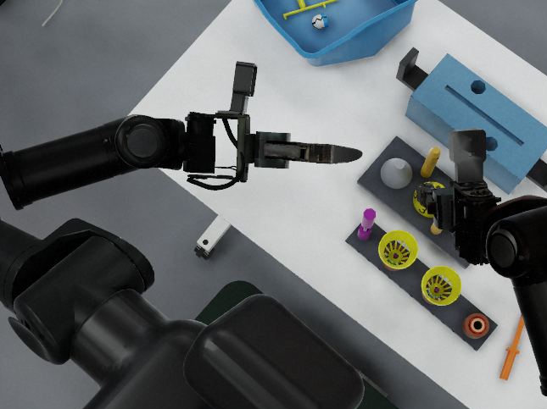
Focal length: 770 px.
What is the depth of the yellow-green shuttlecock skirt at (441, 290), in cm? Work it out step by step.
Actual span ≈ 6.6 cm
Edges: (441, 265), (441, 305)
Apparent span = 305 − 265 = 40 px
Depth = focal length × actual span / apparent span = 770 × 6.6 / 40 = 127.0 cm
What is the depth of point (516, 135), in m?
1.337
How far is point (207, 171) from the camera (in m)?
1.147
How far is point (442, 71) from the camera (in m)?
1.361
